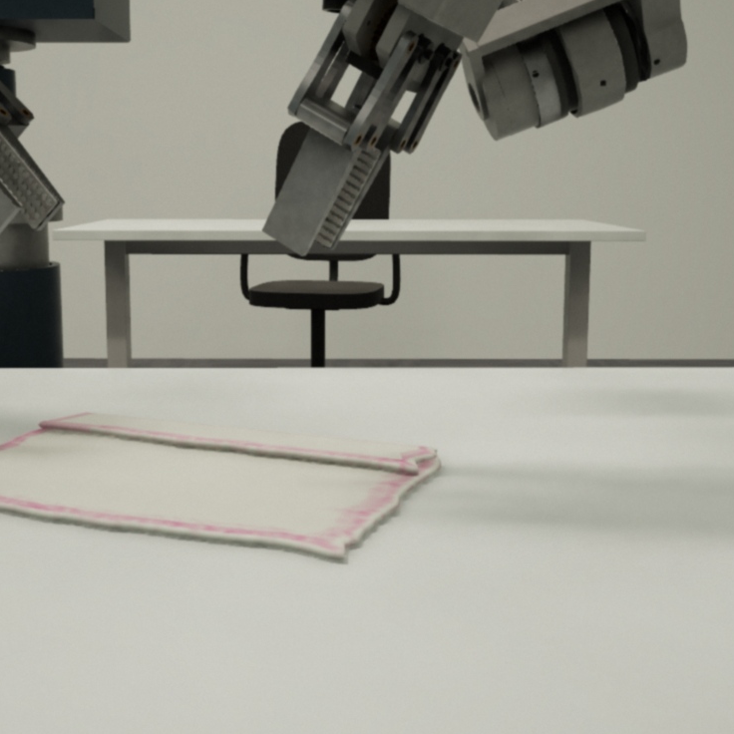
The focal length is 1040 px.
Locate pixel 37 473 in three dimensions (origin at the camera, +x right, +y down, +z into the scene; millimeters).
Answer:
(-160, 52, 506)

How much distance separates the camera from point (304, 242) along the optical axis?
47.2cm

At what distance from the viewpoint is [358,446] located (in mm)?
552

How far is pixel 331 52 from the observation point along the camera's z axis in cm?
43.2

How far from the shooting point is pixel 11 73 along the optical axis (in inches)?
36.71

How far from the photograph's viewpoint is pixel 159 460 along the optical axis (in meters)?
0.530

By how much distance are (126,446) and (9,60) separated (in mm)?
539

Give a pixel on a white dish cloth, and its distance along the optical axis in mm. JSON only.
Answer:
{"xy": [124, 466], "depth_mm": 519}

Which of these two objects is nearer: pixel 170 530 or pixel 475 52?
pixel 170 530

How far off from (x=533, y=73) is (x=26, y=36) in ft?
1.711

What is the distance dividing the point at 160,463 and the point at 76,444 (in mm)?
63

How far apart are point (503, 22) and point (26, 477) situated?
370 millimetres

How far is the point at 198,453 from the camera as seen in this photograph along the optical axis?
1.786ft

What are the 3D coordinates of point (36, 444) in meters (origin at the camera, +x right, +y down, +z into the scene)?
(-0.178, 0.042, 0.559)

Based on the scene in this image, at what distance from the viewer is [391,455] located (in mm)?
531

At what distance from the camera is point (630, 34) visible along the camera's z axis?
620 mm

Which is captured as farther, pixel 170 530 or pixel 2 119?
pixel 2 119

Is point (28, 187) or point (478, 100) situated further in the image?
point (478, 100)
